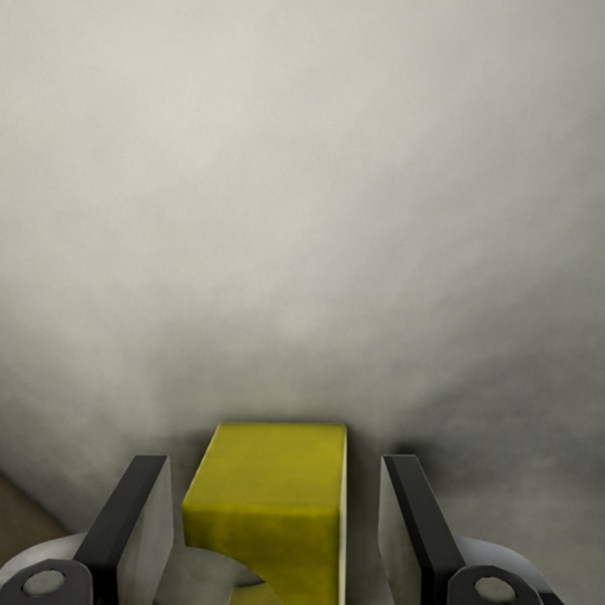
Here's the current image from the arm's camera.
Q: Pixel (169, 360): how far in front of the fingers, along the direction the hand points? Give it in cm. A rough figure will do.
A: 1 cm.
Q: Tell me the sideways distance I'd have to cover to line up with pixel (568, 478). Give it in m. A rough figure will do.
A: 0.07 m to the right.
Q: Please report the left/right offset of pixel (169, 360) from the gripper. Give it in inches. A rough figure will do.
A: 1 in to the left.
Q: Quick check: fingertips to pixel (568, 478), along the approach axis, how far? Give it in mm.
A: 6 mm.
